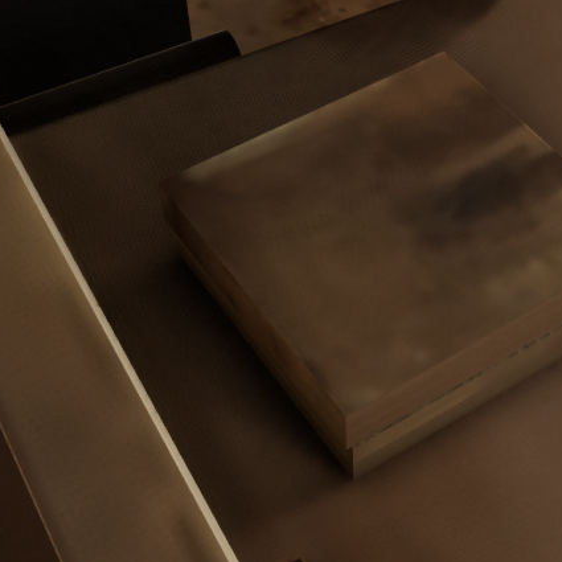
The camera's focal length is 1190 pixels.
**How much extra distance from the camera does point 130,56 have compared with point 21,228 in mm?**
~318 mm

**How far does the camera sit from point 302,197 in mm?**
~345 mm

**What's the straight distance from point 243,410 over to the wooden square block at 348,213 in mm?**
~63 mm

**Depth reading at the wooden square block at 348,213 in mm?**
~340 mm

**Judge whether point 243,410 lies more than 160 mm away from the camera.**
yes

**closer one? point 1,165 / point 119,556**
point 119,556

**In this picture, how far from the camera is point 454,471 in mm?**
~322 mm

